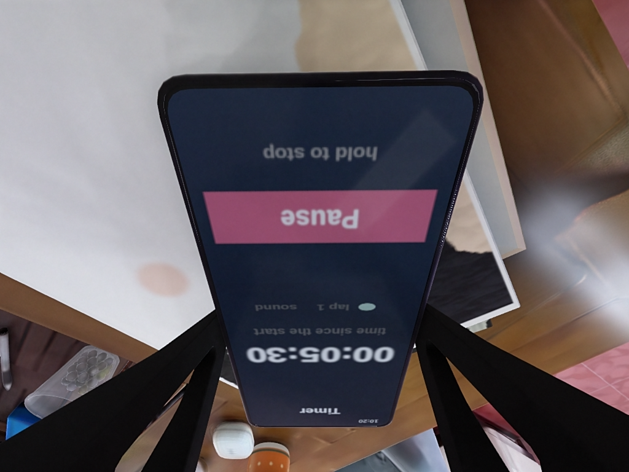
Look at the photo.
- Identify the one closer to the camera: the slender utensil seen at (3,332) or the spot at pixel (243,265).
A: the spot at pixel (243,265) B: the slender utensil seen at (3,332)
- A
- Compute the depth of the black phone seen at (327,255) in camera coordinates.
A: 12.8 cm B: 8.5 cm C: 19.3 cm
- B
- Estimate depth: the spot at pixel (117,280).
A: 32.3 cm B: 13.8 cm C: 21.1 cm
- B
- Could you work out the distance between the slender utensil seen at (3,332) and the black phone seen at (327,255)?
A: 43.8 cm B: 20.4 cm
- A
